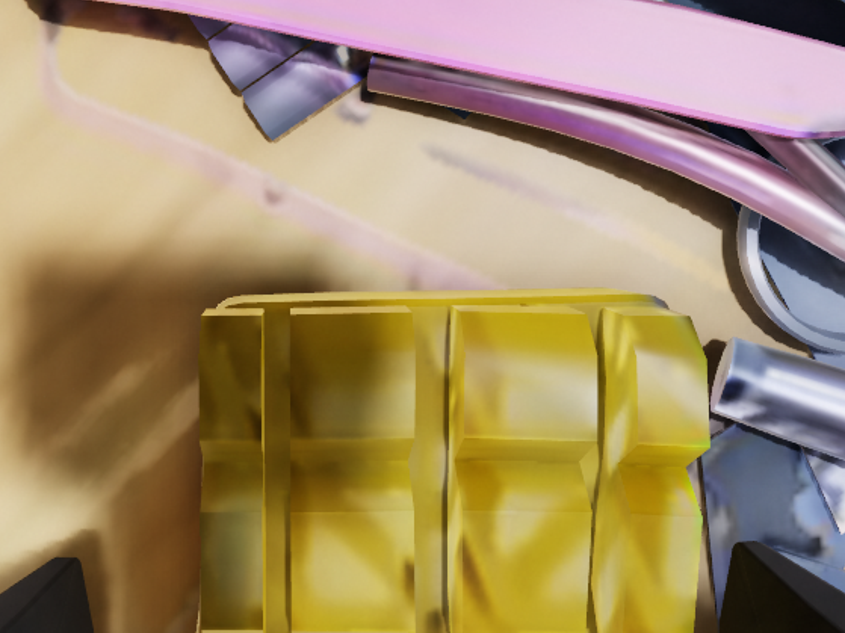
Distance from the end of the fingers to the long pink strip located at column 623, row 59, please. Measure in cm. ~6.7 cm
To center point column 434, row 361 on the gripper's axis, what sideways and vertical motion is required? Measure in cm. right 0.4 cm, then up 2.5 cm
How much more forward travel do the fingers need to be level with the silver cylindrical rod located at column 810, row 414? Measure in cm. ~1.1 cm
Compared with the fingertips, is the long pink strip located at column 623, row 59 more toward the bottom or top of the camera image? top
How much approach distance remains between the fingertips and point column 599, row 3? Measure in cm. ~2.4 cm
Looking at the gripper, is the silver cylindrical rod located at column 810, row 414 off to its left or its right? right
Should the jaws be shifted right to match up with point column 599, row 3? yes
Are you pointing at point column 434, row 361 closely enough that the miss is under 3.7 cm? yes
